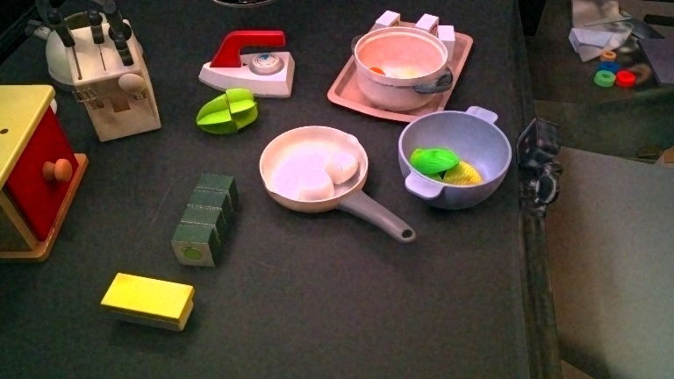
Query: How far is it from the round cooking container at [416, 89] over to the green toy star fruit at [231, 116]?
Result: 22.6 centimeters
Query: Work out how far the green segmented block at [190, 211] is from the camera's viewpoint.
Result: 54.5 centimeters
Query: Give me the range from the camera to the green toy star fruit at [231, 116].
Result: 66.4 centimeters
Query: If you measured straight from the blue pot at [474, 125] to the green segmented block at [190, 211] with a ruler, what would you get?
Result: 32.4 centimeters
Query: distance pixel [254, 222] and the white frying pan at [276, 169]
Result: 7.4 centimeters
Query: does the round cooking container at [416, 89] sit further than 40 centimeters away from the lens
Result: yep
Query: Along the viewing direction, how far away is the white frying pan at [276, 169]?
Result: 62.8 centimeters
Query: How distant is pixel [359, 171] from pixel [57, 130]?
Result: 32.7 centimeters
